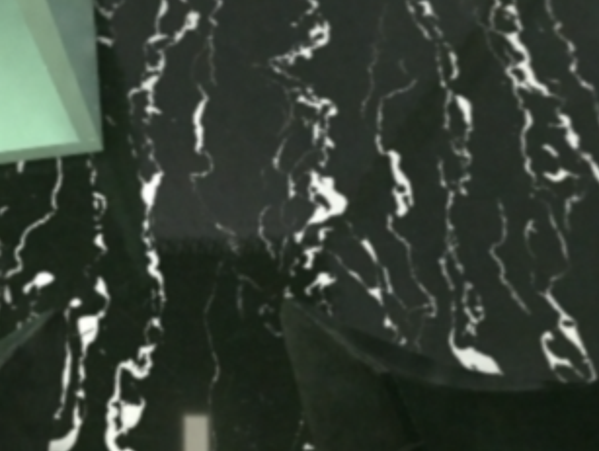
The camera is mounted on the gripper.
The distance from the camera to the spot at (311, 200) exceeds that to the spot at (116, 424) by 9.9 cm.
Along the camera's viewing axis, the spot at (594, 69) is 41.2 cm out.
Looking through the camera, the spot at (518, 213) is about 33.9 cm away.
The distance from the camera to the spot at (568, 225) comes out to 34.3 cm.
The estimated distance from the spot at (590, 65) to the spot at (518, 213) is 14.9 cm.
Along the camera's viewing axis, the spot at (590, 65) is 41.3 cm out.
